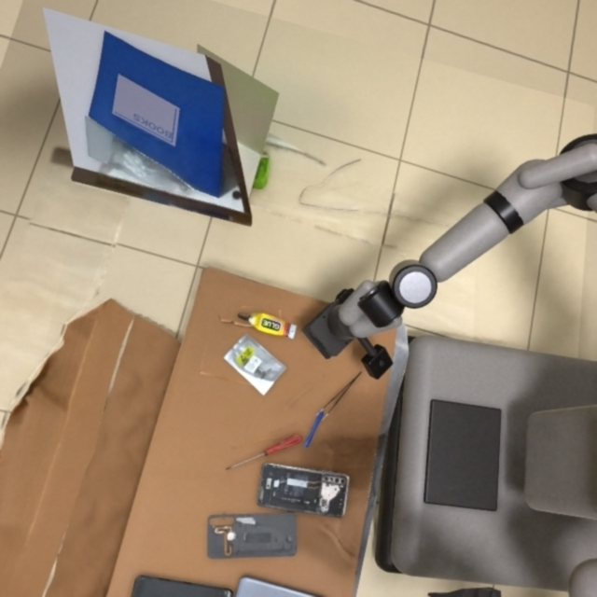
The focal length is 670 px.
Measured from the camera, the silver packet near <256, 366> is 1.2 m away.
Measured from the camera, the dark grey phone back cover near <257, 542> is 1.1 m away.
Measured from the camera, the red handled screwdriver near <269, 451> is 1.2 m away.
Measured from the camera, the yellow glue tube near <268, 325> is 1.2 m away.
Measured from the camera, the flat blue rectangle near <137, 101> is 1.4 m away.
